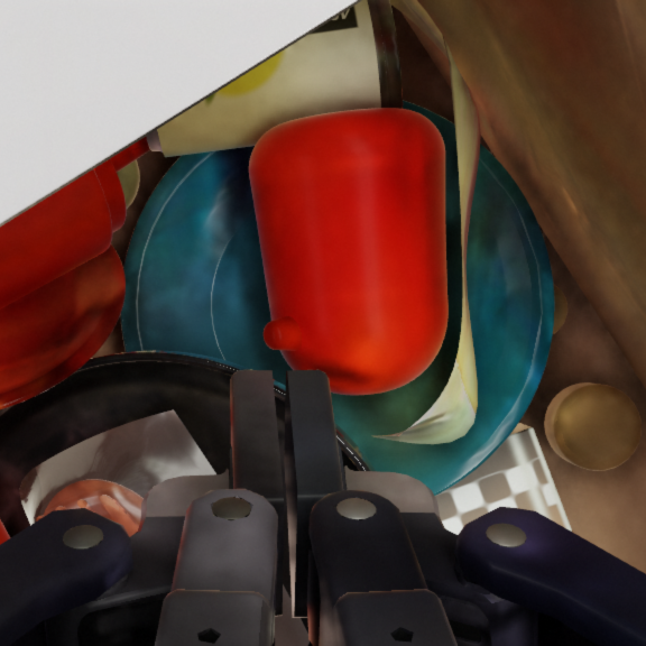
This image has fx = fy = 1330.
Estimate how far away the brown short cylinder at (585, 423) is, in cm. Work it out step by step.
Physical size ≈ 2.3 cm
Edges: (546, 410), (639, 441)
Size in the image = √((639 - 546)² + (441 - 410)²) = 98 px
Depth = focal length · physical size / size in the image = 1330 · 2.3 / 98 = 31.2 cm
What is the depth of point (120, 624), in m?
0.162
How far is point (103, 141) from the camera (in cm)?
17.2
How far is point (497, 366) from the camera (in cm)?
30.3
